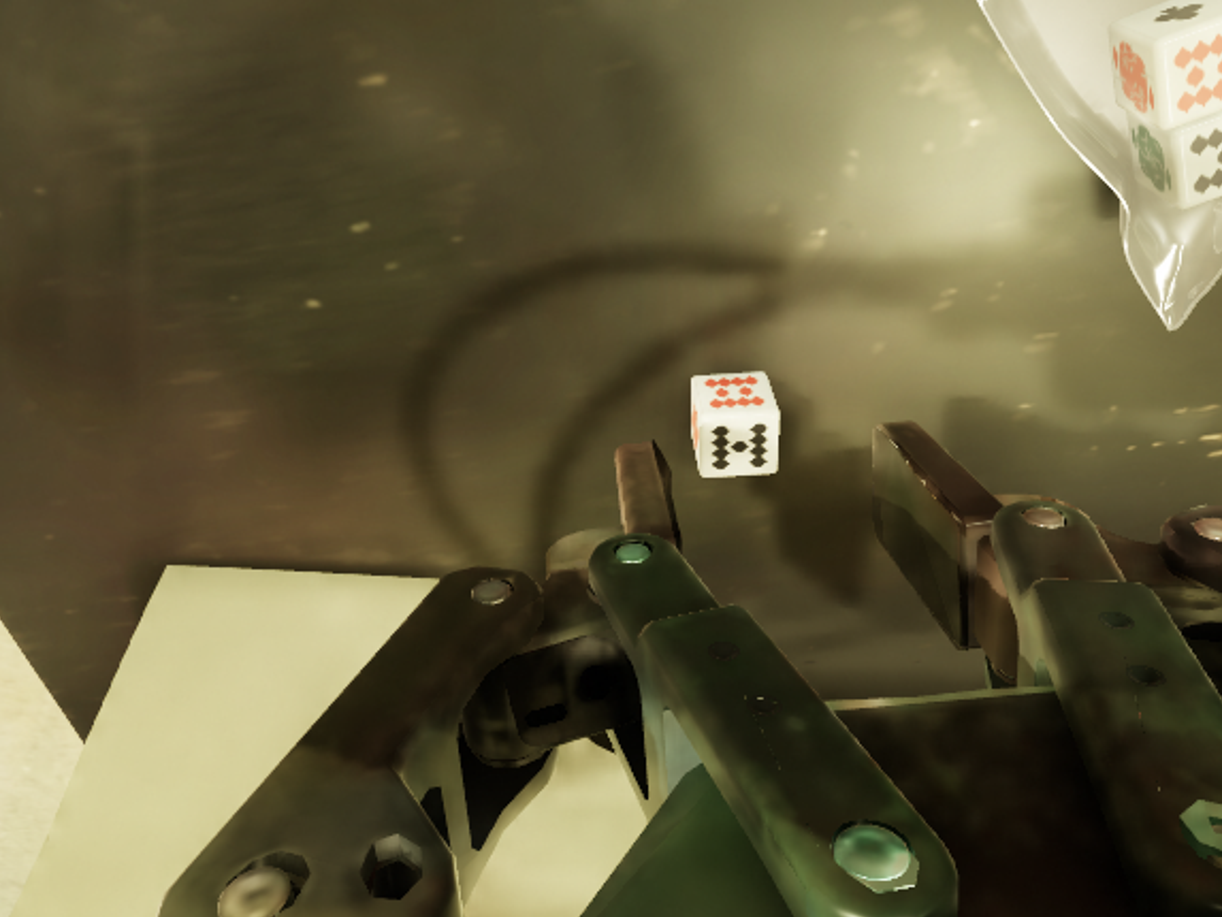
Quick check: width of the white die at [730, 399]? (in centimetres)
1.8 centimetres.
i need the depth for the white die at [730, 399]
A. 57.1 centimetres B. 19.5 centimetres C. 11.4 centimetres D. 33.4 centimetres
B. 19.5 centimetres
